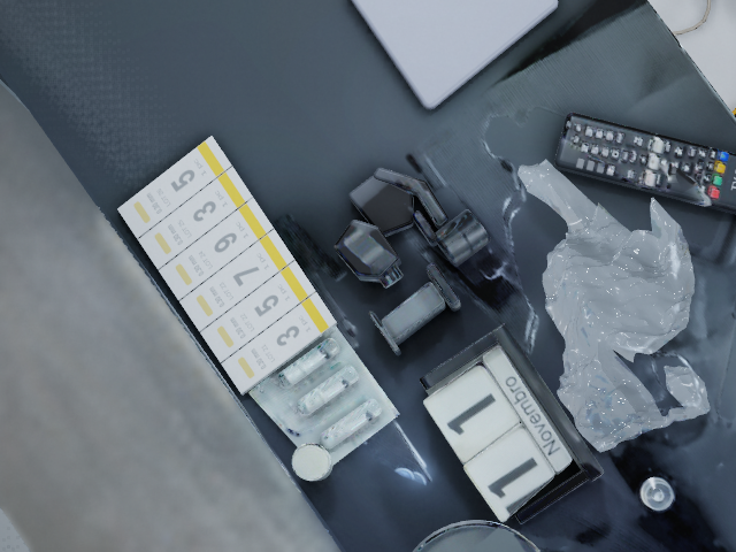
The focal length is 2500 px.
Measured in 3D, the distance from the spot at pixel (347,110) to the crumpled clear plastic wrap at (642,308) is 0.28 m.
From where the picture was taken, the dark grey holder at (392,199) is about 1.97 m away.
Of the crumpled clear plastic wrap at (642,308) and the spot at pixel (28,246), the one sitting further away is the crumpled clear plastic wrap at (642,308).
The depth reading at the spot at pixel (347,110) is 2.00 m.
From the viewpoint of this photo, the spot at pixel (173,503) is 0.97 m away.
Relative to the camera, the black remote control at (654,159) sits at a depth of 1.96 m.
